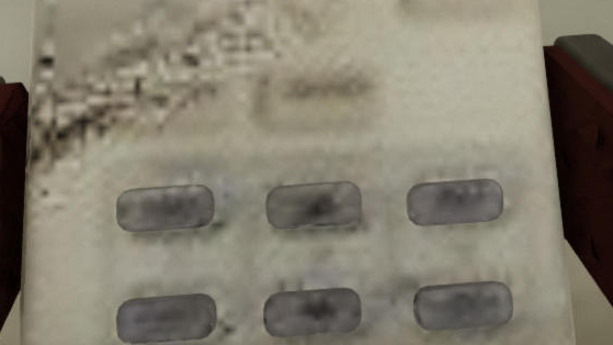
Q: Compute the depth of pixel <99, 106> in camera coordinates. In m, please.
A: 0.060m
Q: How far is pixel <569, 101> from me, looking through this camera, in m?
A: 0.060m
Q: In this picture, how far from the camera is pixel <373, 128>, in m?
A: 0.060m
Q: How far off is pixel <565, 184> from whoever took this picture, in m?
A: 0.063m
Q: Could you tell me how far apart pixel <106, 118> and pixel <565, 184> really are, in m?
A: 0.049m
Q: How far from the camera would you say pixel <106, 118> is, in m?
A: 0.060m
